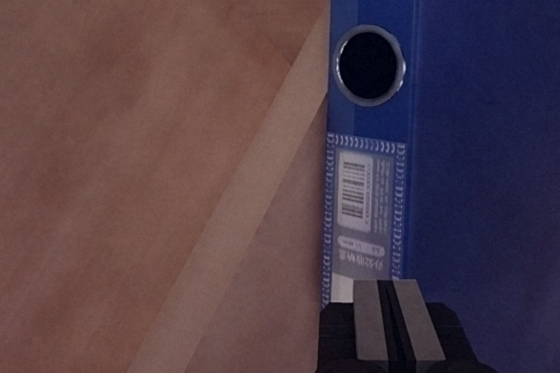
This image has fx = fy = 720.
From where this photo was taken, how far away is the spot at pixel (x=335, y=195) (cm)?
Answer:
~26.6 cm
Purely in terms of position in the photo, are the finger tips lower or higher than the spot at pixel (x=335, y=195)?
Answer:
Lower
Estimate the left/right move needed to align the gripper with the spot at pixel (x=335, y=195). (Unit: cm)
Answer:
Left: 0.8 cm
